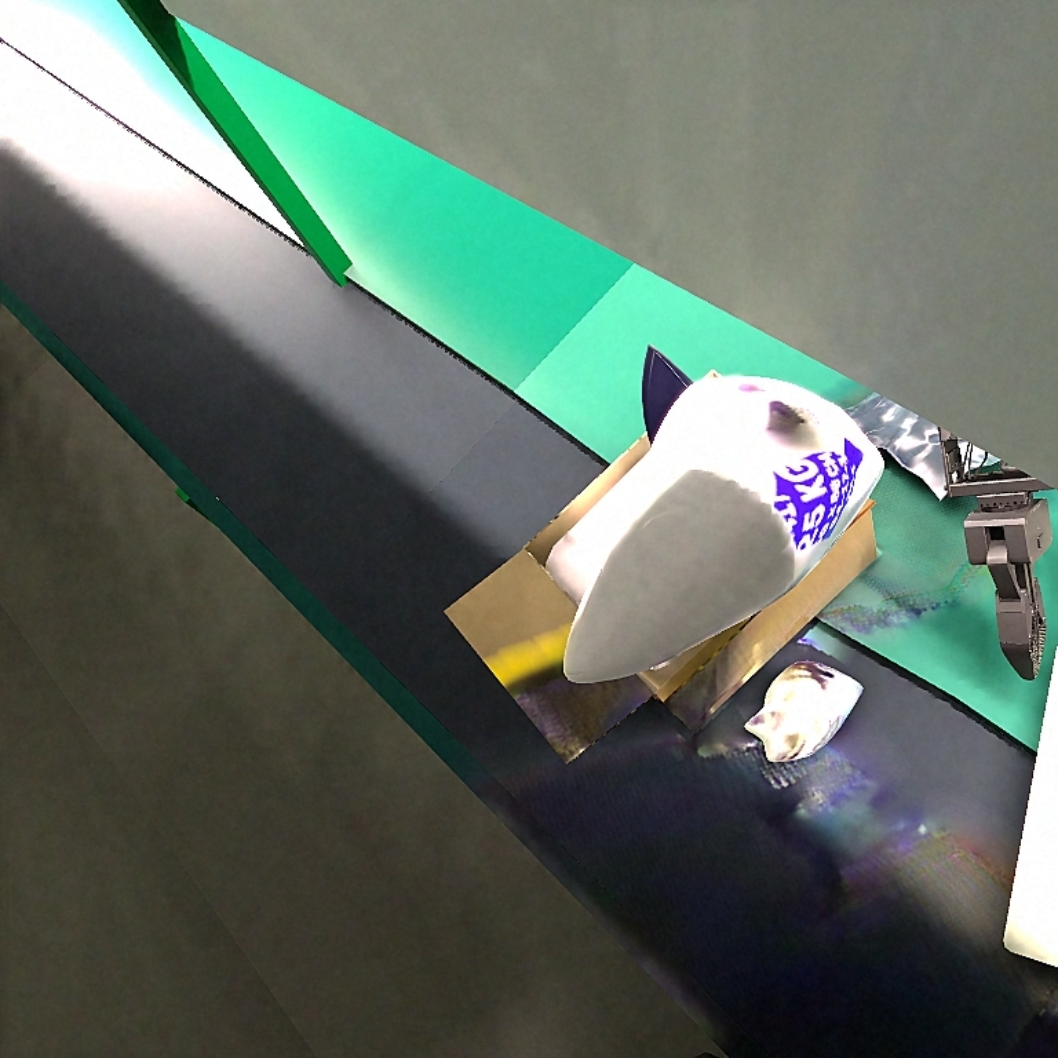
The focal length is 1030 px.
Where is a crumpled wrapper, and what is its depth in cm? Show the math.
Position in the image: (824, 692)
Endpoints: (769, 760), (830, 668)
Size in the image = √((830 − 769)² + (760 − 668)²) = 110 px
Real size ≈ 12.0 cm
Distance = focal length × real size ÷ size in the image = 1030 × 12.0 ÷ 110 = 112.4 cm
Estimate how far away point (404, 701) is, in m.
1.308
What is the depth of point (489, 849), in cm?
191.5
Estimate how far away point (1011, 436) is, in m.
0.638
